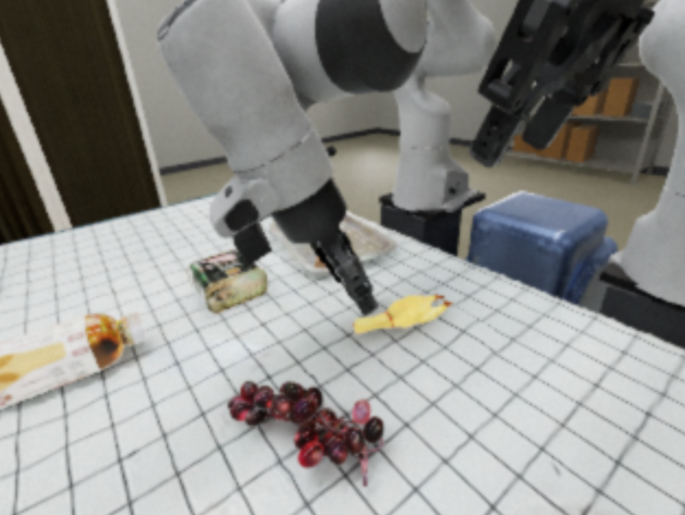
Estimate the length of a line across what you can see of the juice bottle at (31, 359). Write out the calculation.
Real size ≈ 6.5 cm
Edges: (23, 335), (42, 391)
Apparent size = √((42 − 23)² + (391 − 335)²) = 59 px
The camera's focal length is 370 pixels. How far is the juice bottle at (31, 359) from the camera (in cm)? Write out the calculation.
Depth = focal length × real size ÷ apparent size = 370 × 6.5 ÷ 59 = 40.8 cm
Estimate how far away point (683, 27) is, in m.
0.42
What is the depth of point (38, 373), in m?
0.40
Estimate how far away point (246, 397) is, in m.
0.38
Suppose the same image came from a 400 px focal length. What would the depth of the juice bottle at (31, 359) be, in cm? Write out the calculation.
Depth = focal length × real size ÷ apparent size = 400 × 6.5 ÷ 59 = 44.1 cm
